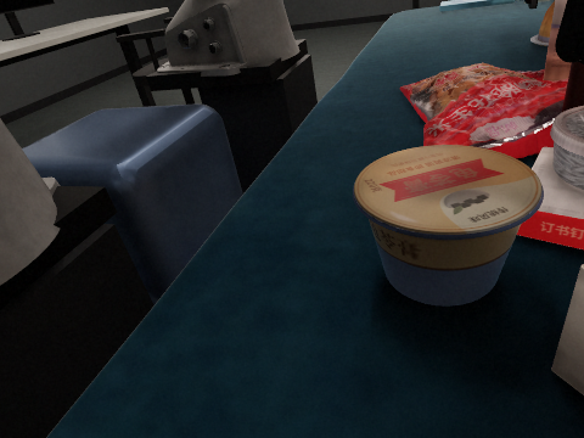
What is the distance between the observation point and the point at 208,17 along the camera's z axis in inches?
22.34

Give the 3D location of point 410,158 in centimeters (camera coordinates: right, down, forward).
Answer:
(5.7, -2.9, 19.6)

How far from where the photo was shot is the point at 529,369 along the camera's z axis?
0.148 meters

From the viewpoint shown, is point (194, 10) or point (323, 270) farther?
point (194, 10)

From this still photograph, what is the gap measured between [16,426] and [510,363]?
26.1cm

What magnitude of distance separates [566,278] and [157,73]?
614 millimetres

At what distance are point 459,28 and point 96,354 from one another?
0.690 metres

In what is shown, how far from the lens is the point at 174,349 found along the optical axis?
0.188m

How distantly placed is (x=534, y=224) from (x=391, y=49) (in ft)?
1.612

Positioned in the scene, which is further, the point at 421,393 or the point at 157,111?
the point at 157,111

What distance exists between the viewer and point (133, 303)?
322mm

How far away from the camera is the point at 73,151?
44.4cm

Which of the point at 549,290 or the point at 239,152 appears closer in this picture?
the point at 549,290

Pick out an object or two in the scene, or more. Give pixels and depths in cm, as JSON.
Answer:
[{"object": "round tapered container", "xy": [459, 240], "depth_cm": 14.9}]

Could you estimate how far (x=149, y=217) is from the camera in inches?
16.40

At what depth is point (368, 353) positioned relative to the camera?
167 mm

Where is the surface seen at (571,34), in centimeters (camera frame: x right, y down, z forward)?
(9.3, -6.2, 13.3)

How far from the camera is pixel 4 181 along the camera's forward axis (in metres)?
0.243
